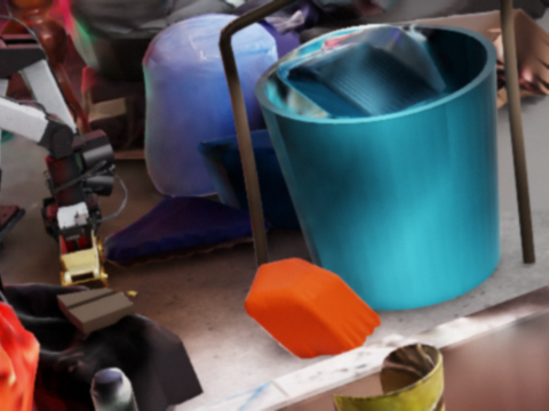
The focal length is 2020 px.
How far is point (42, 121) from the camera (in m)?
3.813
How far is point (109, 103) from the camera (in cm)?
443.8
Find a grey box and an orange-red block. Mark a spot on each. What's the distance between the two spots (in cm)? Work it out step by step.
Grey box: at (105, 307), depth ≈ 346.0 cm
Orange-red block: at (285, 291), depth ≈ 348.7 cm
Gap in the image plane ≈ 31.0 cm
Depth gap = 348.7 - 346.0 = 2.7 cm
Straight-line distance = √(gap in the image plane² + depth gap²) = √(31.0² + 2.7²) = 31.1 cm
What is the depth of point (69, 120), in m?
4.054
